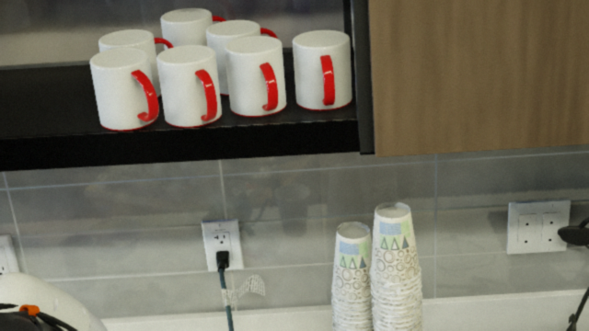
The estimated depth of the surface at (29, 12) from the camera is 1.45 metres.
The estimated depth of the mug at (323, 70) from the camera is 1.17 metres.
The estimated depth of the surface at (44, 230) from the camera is 1.64 metres.
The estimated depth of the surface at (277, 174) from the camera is 1.59 metres.
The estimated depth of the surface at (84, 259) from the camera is 1.67 metres.
